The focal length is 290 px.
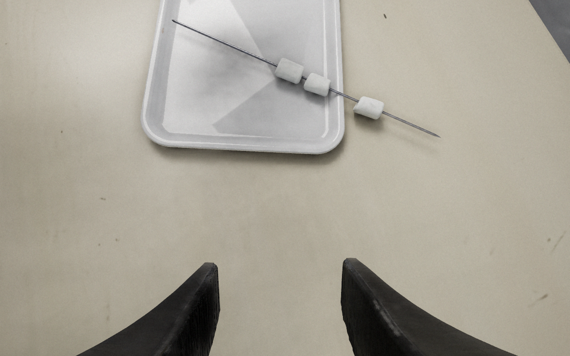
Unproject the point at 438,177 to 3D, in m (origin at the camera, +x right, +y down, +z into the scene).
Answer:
(0.155, -0.001, 0.295)

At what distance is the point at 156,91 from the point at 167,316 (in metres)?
0.256

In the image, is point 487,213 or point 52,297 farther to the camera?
point 487,213

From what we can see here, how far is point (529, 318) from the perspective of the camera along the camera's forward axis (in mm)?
264

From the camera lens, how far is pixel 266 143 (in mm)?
275

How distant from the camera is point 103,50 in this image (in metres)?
0.300

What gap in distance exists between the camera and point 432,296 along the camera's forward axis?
0.262 meters

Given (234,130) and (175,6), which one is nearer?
(234,130)

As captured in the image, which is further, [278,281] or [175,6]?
[175,6]

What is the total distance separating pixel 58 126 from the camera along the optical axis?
27.4 cm

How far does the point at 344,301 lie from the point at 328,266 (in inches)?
6.07

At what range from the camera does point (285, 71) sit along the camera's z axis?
11.33 inches

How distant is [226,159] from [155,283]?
12.4 centimetres

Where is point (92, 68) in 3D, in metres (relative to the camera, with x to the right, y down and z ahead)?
(-0.194, -0.110, 0.294)

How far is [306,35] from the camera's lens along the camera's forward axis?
32.3 cm

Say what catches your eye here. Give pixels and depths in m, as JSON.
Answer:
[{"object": "metal skewer", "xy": [233, 46], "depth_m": 0.298}]

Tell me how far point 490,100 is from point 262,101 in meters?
0.256

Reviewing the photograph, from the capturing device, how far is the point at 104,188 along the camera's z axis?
26.2 centimetres
